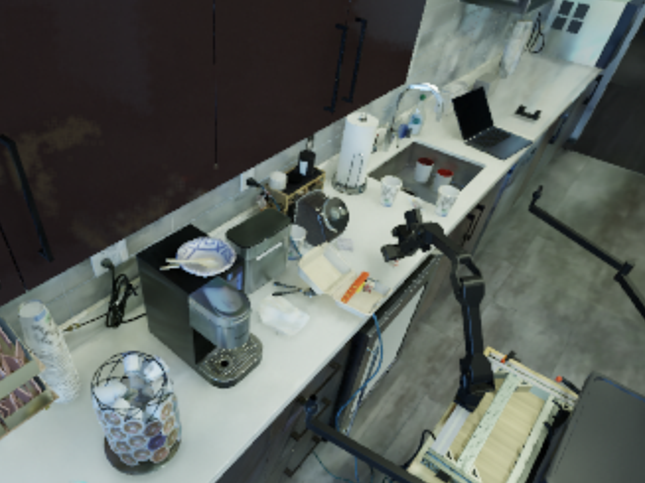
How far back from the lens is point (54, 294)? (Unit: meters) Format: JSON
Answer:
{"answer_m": 1.20}
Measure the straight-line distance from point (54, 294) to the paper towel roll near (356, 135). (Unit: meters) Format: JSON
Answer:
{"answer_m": 1.35}
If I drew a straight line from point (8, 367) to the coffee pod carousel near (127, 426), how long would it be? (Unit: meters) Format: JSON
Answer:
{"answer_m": 0.30}
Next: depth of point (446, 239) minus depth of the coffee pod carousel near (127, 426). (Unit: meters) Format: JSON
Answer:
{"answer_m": 0.58}
